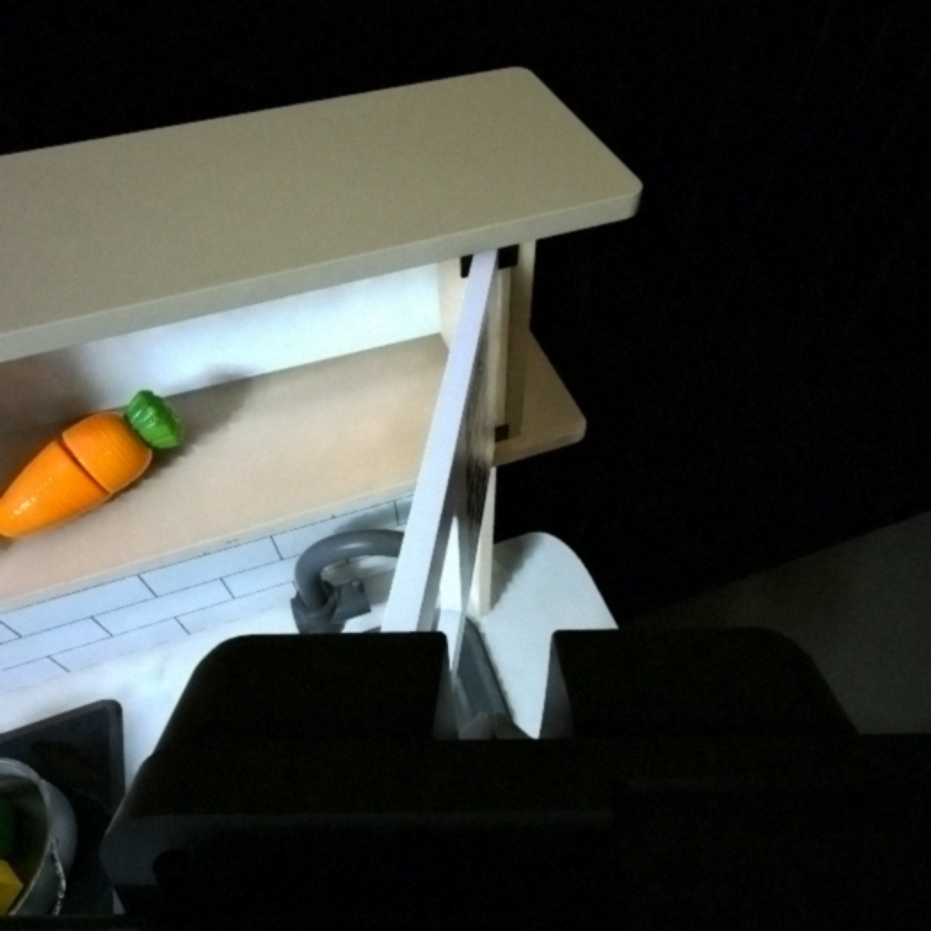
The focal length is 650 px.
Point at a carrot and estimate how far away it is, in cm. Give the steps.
Position in the image: (56, 499)
Endpoints: (9, 536), (83, 467)
Span in the image = sqrt((83 - 9)**2 + (536 - 467)**2) = 101 px
Real span ~ 4.8 cm
Depth = focal length * real span / span in the image = 650 * 4.8 / 101 = 30.9 cm
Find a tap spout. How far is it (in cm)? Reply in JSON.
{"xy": [316, 586], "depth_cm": 50.1}
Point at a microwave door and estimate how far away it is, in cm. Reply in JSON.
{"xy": [467, 406], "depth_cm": 20.6}
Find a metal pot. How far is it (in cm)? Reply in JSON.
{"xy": [48, 831], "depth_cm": 42.4}
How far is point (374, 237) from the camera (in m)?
0.231
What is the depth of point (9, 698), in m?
0.533
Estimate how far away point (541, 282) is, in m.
1.424
